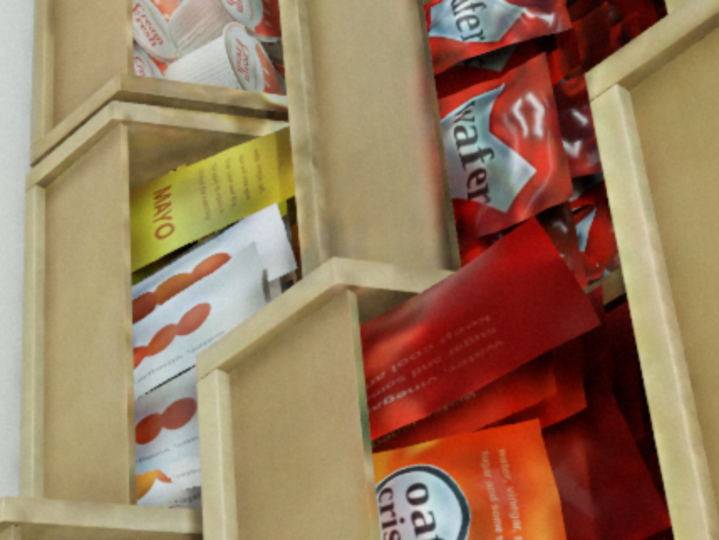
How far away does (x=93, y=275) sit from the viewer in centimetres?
65.2

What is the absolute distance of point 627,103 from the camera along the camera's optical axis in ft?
1.41

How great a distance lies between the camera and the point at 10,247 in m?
0.68

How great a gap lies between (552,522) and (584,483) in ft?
0.08

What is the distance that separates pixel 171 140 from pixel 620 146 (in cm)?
28.7

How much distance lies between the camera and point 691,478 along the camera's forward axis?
374mm

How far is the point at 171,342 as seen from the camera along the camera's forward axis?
2.015ft

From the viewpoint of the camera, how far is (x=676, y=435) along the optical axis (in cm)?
38.1

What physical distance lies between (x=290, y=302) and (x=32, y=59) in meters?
0.28

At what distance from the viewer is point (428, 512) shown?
44.5 centimetres

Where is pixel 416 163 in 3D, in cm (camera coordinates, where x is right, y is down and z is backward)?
(1.5, -2.8, -54.7)

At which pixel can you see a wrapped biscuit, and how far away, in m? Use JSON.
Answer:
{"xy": [501, 319], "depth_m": 0.453}

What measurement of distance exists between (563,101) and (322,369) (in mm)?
132

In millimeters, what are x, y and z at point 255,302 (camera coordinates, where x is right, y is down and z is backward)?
(-30, 9, -597)

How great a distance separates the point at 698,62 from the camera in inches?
16.59
